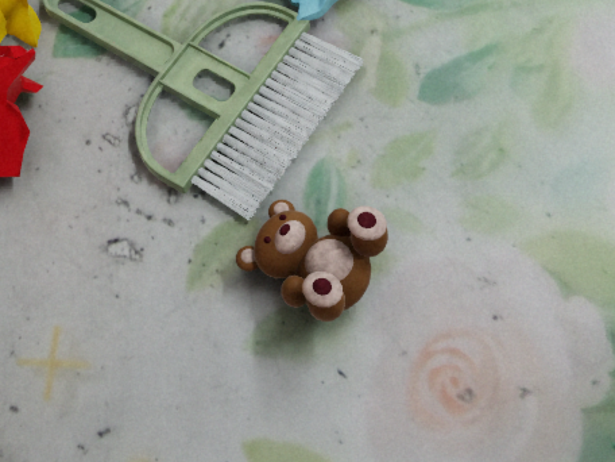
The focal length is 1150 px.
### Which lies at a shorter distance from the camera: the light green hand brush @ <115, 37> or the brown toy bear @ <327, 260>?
The brown toy bear

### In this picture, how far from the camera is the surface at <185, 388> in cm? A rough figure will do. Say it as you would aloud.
Fifty centimetres

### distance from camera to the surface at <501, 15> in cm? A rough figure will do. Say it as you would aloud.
Fifty-six centimetres

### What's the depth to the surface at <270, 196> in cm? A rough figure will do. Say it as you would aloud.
Fifty-three centimetres

